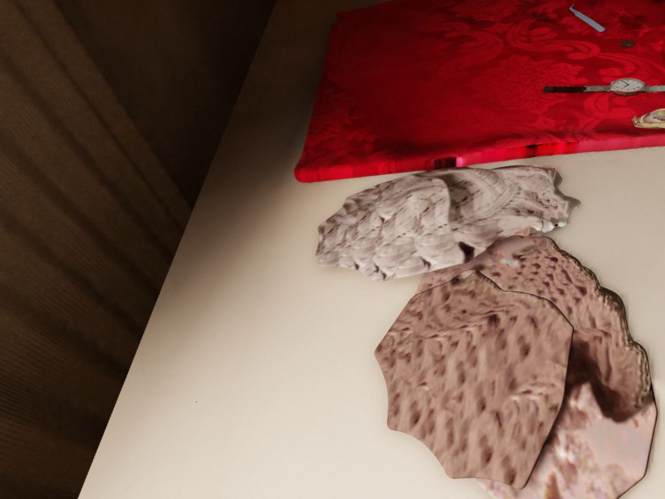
**Question:** Work out how far pixel column 638, row 46 is from the silver wristwatch at column 638, row 88.
A. 84 millimeters
B. 160 millimeters
**Answer:** B

**Question:** Work out how far the gold wristwatch at column 658, row 116 is from the pale rough flat slab at column 456, row 206.
A. 278 millimeters
B. 91 millimeters
C. 159 millimeters
D. 486 millimeters
**Answer:** A

**Question:** Work out how far pixel column 175, row 21 is from pixel column 64, row 211.
A. 1551 millimeters
B. 771 millimeters
C. 3120 millimeters
**Answer:** B

**Question:** Work out how far pixel column 417, row 314 is from pixel column 352, row 228.
A. 139 millimeters
B. 300 millimeters
C. 650 millimeters
**Answer:** A

**Question:** Work out how far pixel column 595, row 440 is from pixel column 596, row 279.
A. 631 millimeters
B. 389 millimeters
C. 239 millimeters
D. 147 millimeters
**Answer:** D

**Question:** What's the depth of the silver wristwatch at column 638, row 88 in this frame?
A. 1061 millimeters
B. 228 millimeters
C. 492 millimeters
**Answer:** C

**Question:** Depth estimate for the gold wristwatch at column 658, row 116, please.
A. 433 millimeters
B. 613 millimeters
C. 306 millimeters
**Answer:** A

**Question:** Which is closest to the camera between the pale rough flat slab at column 456, row 206 and pixel column 596, row 279?
A. pixel column 596, row 279
B. the pale rough flat slab at column 456, row 206
**Answer:** A

